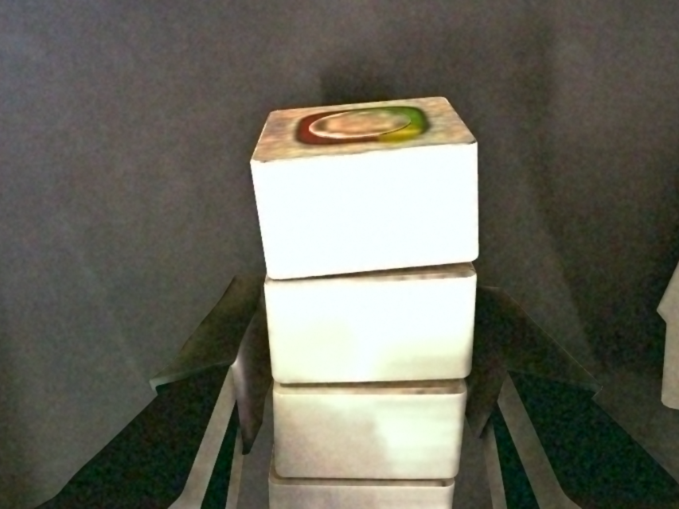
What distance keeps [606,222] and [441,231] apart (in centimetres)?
7.9

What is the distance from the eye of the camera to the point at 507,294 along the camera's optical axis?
5.41 inches

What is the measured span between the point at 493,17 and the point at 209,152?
73mm

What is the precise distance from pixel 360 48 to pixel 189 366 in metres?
0.08

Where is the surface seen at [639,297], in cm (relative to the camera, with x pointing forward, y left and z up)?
(18.5, -8.1, -1.2)

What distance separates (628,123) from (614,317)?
0.05 m

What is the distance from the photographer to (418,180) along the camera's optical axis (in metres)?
0.11

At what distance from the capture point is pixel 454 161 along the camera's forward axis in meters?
0.11

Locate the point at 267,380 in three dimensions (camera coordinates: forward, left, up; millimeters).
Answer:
(142, 15, -26)

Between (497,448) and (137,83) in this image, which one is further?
(137,83)

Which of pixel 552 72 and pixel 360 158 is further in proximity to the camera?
pixel 552 72

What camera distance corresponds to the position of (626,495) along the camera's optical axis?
0.09 m

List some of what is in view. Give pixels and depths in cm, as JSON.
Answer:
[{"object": "white block", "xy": [381, 215], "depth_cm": 11.4}]

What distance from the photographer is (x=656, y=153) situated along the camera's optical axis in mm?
168

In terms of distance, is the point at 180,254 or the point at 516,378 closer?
the point at 516,378

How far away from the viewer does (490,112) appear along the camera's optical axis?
0.538 ft

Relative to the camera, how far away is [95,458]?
0.10 meters

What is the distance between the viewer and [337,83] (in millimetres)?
161
